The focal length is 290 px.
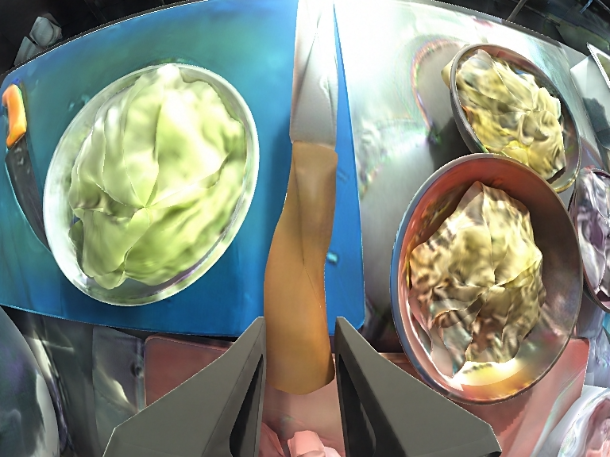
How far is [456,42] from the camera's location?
0.924 ft

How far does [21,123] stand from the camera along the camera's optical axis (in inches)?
8.76

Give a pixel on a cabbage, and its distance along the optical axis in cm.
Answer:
(182,185), 14.4 cm

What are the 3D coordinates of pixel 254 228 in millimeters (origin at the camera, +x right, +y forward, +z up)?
(-37, 212, 0)

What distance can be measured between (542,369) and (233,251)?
25.6cm

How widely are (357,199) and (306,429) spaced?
181 millimetres

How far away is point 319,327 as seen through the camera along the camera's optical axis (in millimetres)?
108

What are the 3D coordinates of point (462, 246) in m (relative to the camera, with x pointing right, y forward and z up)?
(0.113, 0.188, -0.013)

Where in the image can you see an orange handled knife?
(16, 155)

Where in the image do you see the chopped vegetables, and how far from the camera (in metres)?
(465,288), 0.191 metres

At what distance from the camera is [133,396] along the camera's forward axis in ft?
0.668

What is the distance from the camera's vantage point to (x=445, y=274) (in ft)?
0.633

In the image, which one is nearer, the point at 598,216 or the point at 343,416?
the point at 343,416

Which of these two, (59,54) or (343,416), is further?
(59,54)

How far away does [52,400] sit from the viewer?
0.651 feet

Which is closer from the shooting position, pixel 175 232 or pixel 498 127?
pixel 175 232

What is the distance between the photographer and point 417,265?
194mm

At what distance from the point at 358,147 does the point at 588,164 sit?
0.339m

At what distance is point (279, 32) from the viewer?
0.248 m

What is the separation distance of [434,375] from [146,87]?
25.9 cm
